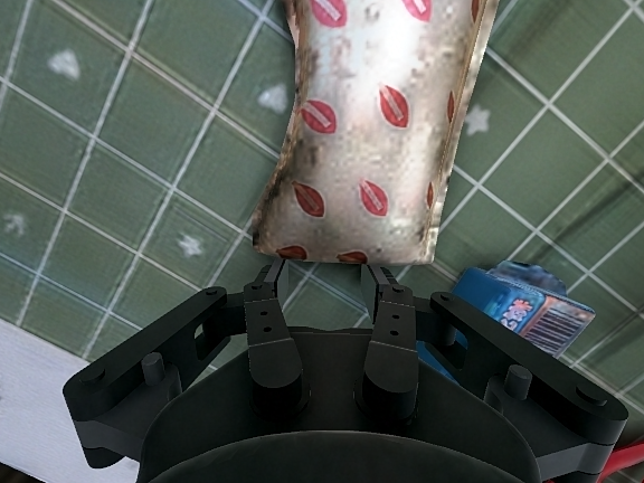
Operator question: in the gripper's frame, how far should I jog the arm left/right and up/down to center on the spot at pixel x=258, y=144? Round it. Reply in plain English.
It's 1 inch to the left and 3 inches up.
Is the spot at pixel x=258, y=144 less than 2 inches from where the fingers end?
No
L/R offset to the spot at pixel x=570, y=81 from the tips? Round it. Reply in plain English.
Estimate: 5 inches to the right.
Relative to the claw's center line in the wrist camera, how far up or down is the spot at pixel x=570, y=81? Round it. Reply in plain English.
Should be 4 inches up.
